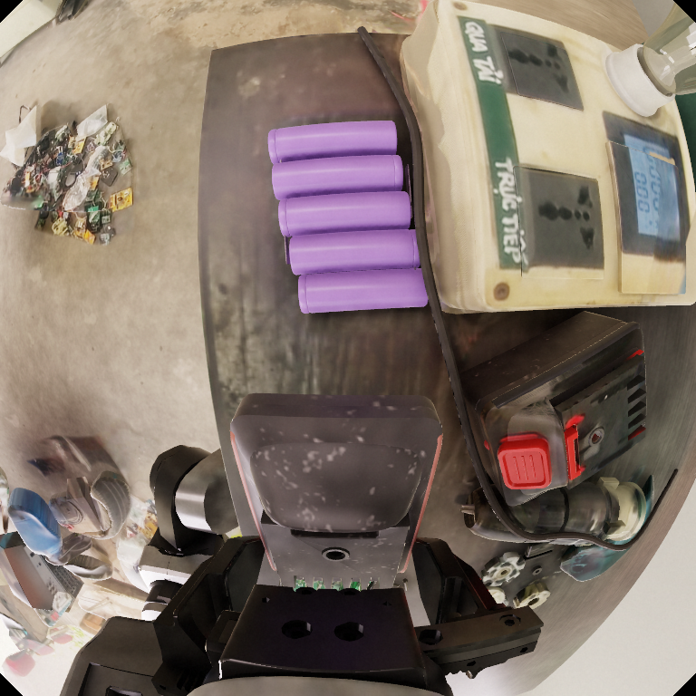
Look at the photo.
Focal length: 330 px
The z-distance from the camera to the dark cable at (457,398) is sixteen centimetres.
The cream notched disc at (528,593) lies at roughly twenty-three centimetres from the camera.
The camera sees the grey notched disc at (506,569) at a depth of twenty-two centimetres.
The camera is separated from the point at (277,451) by ten centimetres.
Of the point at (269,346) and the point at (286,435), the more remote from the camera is the point at (269,346).
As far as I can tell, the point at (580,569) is twenty-two centimetres from the camera.
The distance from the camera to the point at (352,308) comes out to sixteen centimetres.
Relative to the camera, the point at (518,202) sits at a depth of eleven centimetres.
